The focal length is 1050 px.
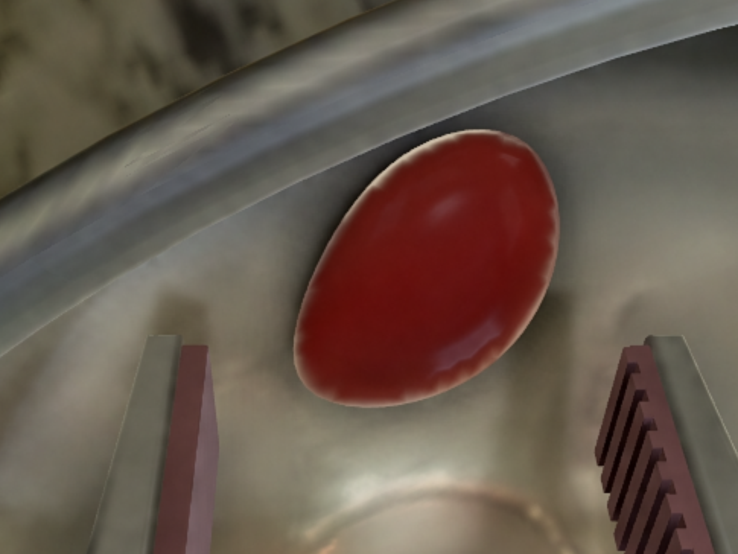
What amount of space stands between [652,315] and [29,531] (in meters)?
0.106

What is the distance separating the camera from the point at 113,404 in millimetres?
165

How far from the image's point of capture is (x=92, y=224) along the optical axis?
48mm

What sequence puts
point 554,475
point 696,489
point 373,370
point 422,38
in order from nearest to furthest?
point 422,38 < point 696,489 < point 373,370 < point 554,475

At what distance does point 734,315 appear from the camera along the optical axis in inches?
6.54

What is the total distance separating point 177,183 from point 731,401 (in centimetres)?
14.1

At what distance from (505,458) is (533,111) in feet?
0.183

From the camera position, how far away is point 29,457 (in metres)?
0.165

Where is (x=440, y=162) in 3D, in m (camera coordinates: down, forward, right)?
(-0.016, 0.144, 0.010)

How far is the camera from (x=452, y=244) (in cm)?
14.4

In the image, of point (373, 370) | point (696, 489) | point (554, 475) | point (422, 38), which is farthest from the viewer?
point (554, 475)

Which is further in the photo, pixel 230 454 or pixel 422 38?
pixel 230 454

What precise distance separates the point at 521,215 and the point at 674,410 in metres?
0.040

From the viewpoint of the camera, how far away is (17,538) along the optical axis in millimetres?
170

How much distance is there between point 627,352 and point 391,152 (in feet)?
0.166

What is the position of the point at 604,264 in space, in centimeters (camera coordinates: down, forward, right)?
(-0.2, 16.3, 3.6)

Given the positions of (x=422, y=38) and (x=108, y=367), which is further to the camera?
(x=108, y=367)

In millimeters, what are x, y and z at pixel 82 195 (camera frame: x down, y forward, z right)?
(-4, 48, -13)

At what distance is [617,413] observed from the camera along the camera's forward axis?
0.126 meters

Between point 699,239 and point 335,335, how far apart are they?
58 mm

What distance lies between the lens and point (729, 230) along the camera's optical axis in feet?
0.532

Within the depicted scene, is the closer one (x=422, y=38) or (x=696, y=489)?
(x=422, y=38)

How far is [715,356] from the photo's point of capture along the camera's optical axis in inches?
6.61
